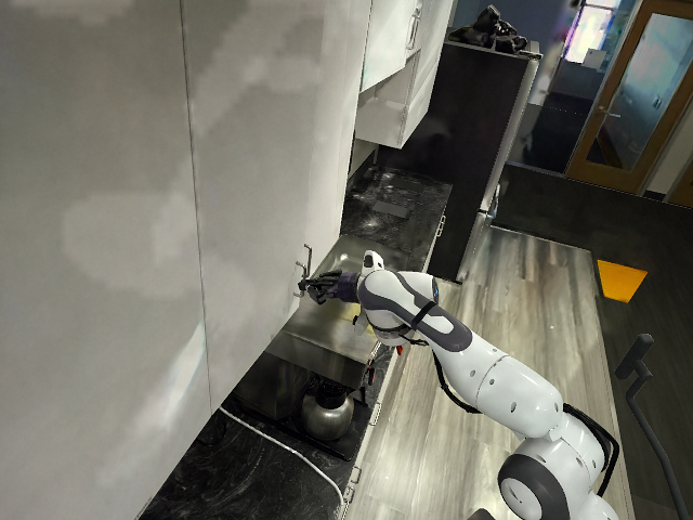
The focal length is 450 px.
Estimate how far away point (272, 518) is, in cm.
123.2
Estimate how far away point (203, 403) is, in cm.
88.6
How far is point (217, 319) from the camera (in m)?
0.831
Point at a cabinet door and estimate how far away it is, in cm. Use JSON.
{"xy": [244, 145], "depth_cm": 72.6}
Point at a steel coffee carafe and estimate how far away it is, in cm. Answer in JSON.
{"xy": [332, 414], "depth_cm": 137.6}
